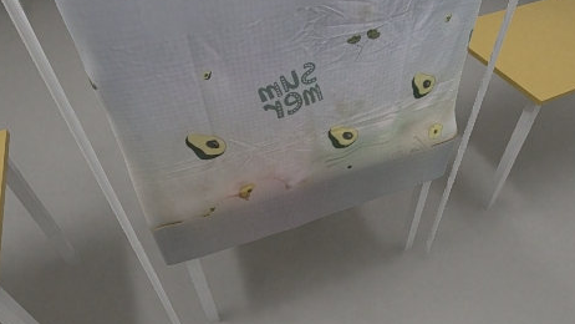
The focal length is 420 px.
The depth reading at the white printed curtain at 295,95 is 0.98 m.
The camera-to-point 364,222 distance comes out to 2.03 m.
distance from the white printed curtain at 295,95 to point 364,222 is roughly 1.19 m
